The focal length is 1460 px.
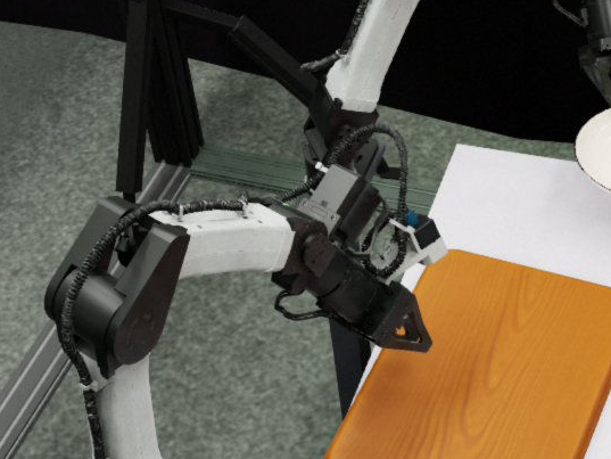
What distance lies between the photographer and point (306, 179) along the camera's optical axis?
1.919 meters

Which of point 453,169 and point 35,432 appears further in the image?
point 35,432

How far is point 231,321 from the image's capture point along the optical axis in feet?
8.765

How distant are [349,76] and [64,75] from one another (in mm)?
1594

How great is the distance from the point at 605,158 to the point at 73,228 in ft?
4.523

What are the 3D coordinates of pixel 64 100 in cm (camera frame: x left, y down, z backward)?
(53.0, -28.3, -319.2)

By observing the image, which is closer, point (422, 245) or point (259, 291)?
point (422, 245)

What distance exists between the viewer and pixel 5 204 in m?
2.968

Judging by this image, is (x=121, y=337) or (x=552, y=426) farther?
(x=552, y=426)

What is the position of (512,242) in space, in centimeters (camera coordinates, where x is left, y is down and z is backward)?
(-26.0, 1.6, -183.5)

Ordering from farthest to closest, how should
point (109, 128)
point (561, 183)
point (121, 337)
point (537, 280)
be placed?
point (109, 128) → point (561, 183) → point (537, 280) → point (121, 337)

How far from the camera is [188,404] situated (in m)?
2.542

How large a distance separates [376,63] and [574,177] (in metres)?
0.320

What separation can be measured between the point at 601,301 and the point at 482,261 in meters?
0.153

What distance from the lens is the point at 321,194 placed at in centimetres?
151.8

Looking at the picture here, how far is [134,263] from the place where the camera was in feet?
4.135

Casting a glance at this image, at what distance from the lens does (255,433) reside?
2482 millimetres

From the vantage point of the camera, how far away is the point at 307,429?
2.476 metres

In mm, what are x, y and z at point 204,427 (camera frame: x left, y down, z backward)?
(174, 340, -2502)

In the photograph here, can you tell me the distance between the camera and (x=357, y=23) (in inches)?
69.19

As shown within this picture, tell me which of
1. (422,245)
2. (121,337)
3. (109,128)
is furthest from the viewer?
(109,128)

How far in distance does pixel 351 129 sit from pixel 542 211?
0.271 m

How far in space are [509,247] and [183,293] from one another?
3.387 ft
